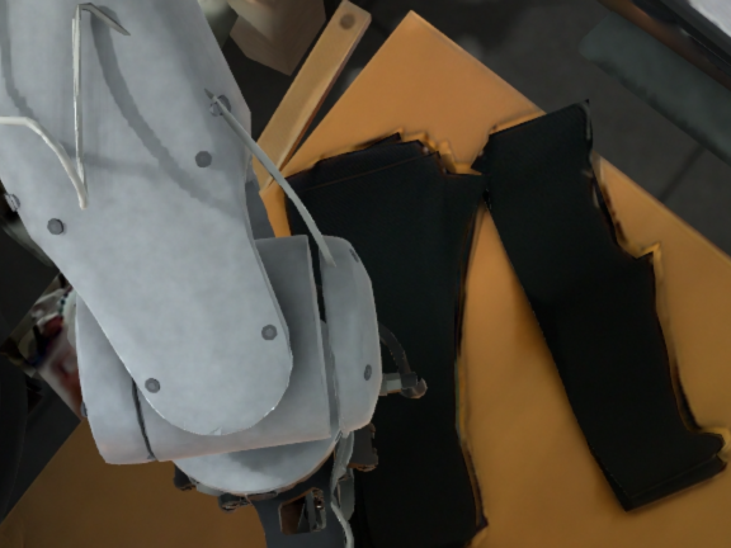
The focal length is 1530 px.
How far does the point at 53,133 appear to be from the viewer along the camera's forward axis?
1.617 ft

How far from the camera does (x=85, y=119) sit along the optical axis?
491 mm

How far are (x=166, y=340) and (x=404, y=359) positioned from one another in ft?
0.697

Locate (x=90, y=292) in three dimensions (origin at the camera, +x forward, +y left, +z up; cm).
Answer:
(50.6, 9.0, -0.6)

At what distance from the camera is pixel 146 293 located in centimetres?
50.3

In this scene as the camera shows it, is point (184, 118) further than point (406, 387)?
No

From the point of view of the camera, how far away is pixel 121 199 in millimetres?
497

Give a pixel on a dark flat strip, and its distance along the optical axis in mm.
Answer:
(729, 113), 1080 mm

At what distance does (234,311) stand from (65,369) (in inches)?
27.06

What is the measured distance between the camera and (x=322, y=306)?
0.940 meters

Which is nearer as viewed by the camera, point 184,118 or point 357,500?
point 184,118

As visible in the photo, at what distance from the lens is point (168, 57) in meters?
0.494

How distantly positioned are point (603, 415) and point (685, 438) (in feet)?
0.170

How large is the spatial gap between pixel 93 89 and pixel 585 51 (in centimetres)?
66.5

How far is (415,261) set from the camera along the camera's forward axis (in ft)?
3.094

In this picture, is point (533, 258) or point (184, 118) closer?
point (184, 118)

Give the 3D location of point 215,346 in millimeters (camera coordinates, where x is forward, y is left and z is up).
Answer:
(504, 49, -24)

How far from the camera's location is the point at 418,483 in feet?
3.036
